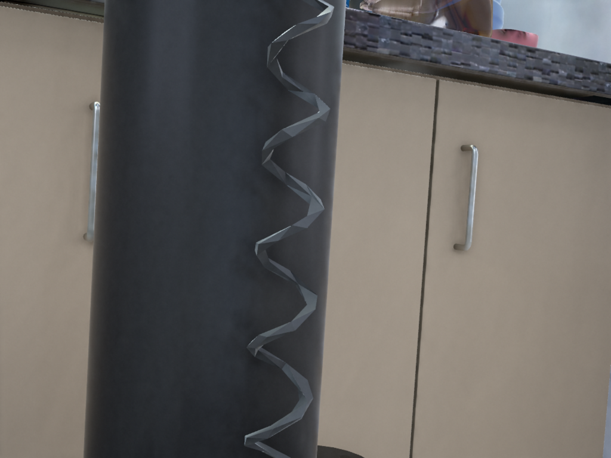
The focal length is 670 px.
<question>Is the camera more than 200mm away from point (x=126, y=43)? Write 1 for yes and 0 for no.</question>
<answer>1</answer>
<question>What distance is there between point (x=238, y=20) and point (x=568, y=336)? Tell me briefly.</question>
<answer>Approximately 864mm.</answer>
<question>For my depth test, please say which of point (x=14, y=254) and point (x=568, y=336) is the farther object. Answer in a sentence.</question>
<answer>Point (x=568, y=336) is further.</answer>
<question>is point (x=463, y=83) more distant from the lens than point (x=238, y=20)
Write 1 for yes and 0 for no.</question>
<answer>1</answer>
